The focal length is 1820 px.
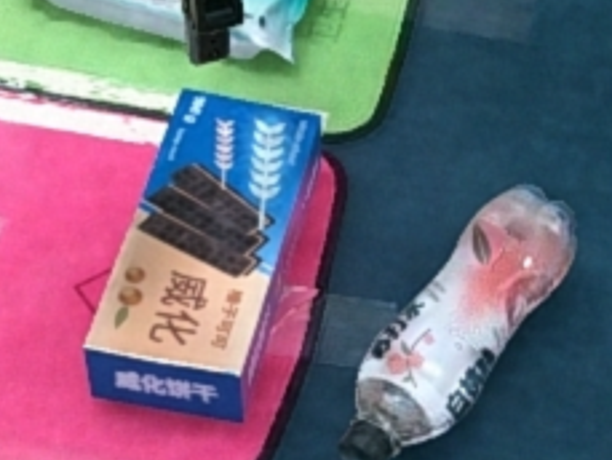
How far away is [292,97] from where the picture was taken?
1.241 metres

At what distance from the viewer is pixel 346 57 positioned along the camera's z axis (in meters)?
1.265

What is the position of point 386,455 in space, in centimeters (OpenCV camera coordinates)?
(4.5, 12.6, 102.2)

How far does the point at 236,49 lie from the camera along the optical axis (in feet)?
4.081

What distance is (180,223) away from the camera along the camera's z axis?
1103 millimetres

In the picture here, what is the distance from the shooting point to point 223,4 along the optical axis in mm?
912

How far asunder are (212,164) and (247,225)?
54 mm

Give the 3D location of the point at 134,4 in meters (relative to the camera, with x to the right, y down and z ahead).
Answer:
(-0.118, -0.155, 1.252)

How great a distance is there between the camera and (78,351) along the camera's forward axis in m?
1.111

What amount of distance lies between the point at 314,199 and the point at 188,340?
0.573 ft

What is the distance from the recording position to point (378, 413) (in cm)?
102.8

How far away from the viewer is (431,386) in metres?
1.026

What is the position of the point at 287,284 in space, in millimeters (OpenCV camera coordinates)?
(-12, 34, 1142)

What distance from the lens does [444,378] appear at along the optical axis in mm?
1029
